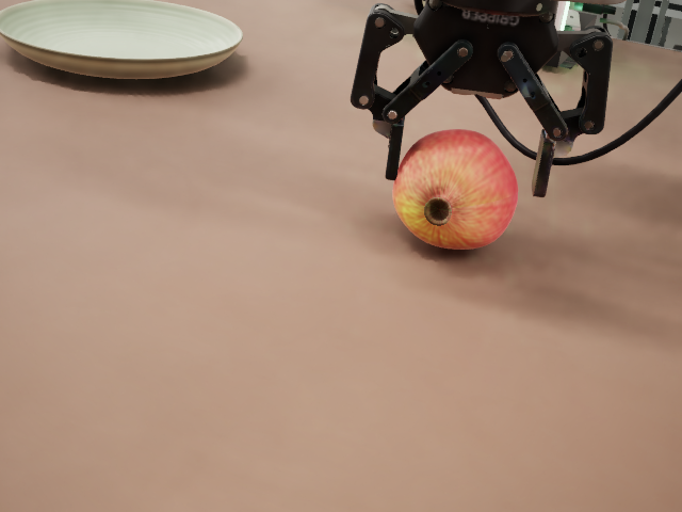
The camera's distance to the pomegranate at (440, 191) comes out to 0.536m.
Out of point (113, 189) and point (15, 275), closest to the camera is point (15, 275).
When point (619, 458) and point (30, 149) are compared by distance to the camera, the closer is point (619, 458).
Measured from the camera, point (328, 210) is 0.611m away.
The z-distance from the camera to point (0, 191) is 0.581m.
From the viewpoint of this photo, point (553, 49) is 0.522m away.
